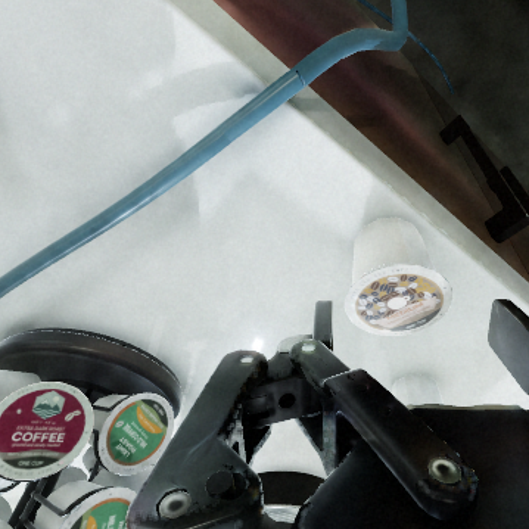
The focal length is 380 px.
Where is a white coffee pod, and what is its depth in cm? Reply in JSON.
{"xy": [391, 282], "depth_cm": 16.8}
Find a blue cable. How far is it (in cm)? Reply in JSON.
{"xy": [75, 236], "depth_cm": 17.3}
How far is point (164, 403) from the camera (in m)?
0.265
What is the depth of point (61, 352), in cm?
25.8
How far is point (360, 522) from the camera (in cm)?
6.7
